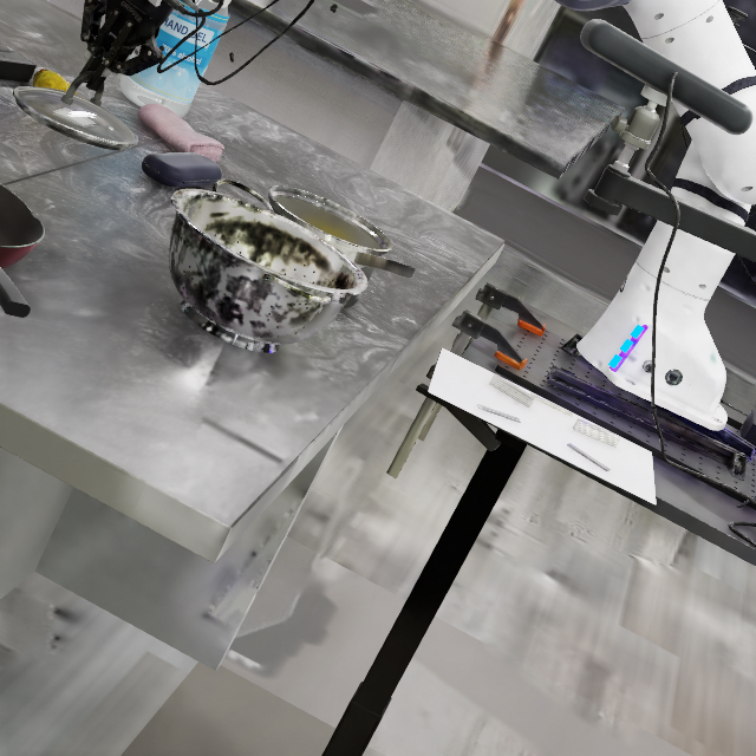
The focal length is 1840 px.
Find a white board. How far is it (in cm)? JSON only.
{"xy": [545, 421], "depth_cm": 226.0}
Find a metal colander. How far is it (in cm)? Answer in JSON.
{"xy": [228, 243], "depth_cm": 220.1}
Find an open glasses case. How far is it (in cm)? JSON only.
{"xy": [178, 174], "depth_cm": 253.7}
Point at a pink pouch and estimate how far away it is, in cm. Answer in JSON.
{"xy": [165, 121], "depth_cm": 278.0}
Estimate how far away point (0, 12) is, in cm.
305.8
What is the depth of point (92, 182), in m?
2.407
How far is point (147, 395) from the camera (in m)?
1.826
